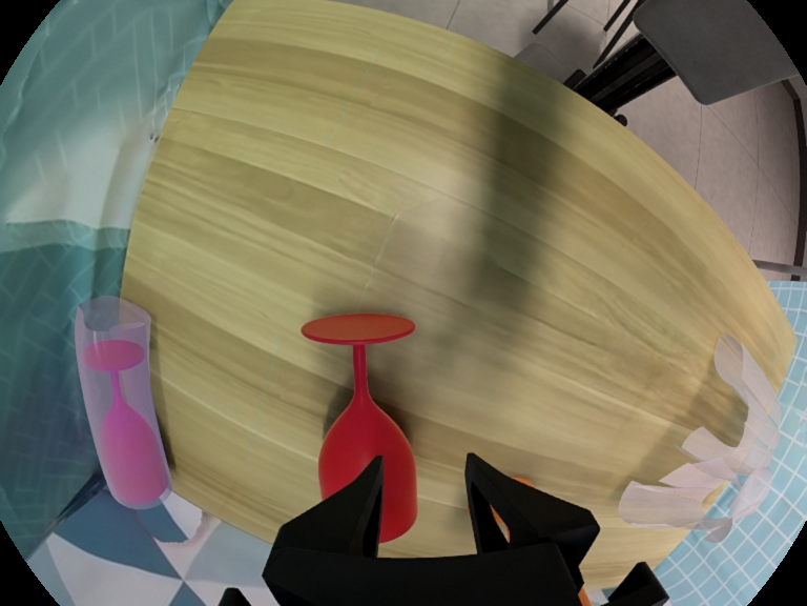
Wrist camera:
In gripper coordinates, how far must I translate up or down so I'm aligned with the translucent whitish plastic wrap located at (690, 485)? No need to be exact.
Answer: down: 8 inches
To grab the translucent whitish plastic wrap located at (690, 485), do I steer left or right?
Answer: right
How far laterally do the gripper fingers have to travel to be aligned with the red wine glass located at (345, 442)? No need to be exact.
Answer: left: 2 inches
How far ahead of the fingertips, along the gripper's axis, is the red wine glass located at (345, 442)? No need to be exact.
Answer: 2 inches
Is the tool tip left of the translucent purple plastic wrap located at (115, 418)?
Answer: no
